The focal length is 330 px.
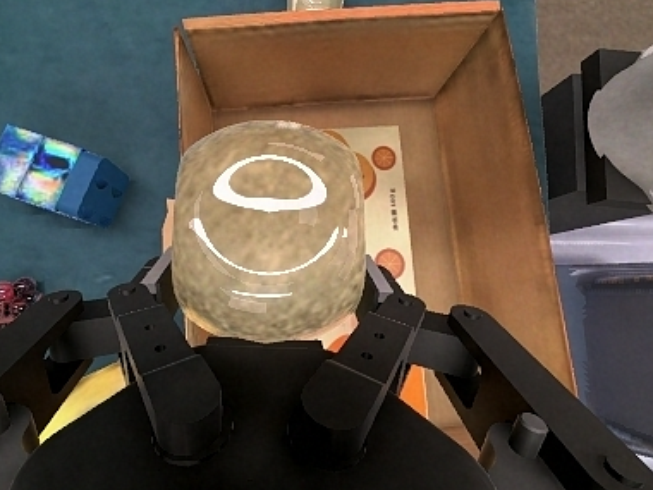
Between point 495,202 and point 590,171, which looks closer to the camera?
point 495,202

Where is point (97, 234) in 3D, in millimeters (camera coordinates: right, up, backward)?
(-244, 11, -307)

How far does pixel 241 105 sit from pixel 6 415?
1.122 feet

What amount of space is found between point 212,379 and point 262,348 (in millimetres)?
24

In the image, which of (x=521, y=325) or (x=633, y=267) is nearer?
(x=521, y=325)

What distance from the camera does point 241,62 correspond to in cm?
28.4

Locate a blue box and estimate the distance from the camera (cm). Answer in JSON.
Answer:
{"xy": [62, 174], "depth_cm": 25.3}

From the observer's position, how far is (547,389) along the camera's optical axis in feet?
0.276

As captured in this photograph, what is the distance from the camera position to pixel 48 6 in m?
0.329

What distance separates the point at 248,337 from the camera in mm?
121

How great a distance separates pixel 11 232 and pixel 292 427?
40.0 centimetres

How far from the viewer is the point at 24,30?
1.052 ft

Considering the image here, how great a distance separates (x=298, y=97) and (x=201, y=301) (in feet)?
0.968

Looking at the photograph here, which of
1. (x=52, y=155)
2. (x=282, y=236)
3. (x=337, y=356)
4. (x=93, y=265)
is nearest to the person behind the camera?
(x=337, y=356)

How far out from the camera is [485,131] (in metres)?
0.318

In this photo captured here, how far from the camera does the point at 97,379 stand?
9.22 inches

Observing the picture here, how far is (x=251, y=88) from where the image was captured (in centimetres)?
32.0

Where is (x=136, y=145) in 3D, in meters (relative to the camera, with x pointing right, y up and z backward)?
(-0.212, 0.109, -0.327)
